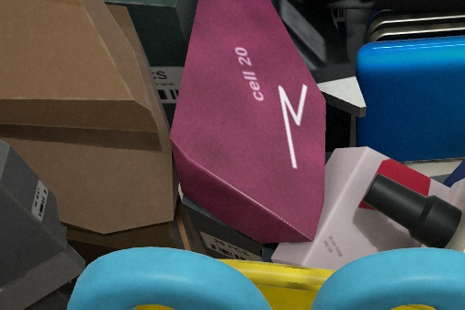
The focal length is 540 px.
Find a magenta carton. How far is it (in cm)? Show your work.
Position in the image: (266, 177)
Edges: (175, 109), (325, 111)
Size in the image = √((325 − 175)² + (111 − 109)²) = 150 px
True size ≈ 6.7 cm
Distance from the camera = focal length × true size ÷ size in the image = 540 × 6.7 ÷ 150 = 24.1 cm
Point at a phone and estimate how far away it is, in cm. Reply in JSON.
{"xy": [391, 33], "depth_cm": 27.9}
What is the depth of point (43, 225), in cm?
20.8
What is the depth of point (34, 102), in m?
0.194
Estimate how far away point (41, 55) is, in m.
0.203
